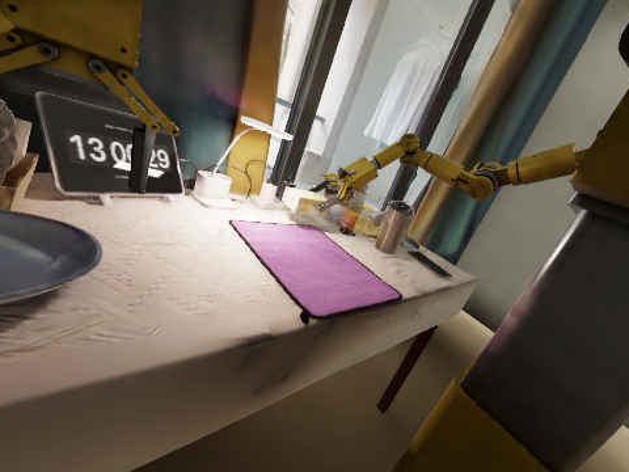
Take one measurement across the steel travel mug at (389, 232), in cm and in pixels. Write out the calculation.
Actual size ~ 14.6 cm
Edges: (380, 251), (400, 212)
Size in the image = sqrt((400 - 380)**2 + (251 - 212)**2) = 44 px
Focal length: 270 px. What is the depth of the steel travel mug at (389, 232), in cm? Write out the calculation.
Depth = focal length * actual size / size in the image = 270 * 14.6 / 44 = 89.6 cm
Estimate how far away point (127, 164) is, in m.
0.59
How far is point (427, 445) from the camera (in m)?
0.42
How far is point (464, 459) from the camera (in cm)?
38.2
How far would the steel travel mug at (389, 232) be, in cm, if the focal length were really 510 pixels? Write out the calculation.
Depth = focal length * actual size / size in the image = 510 * 14.6 / 44 = 169.2 cm
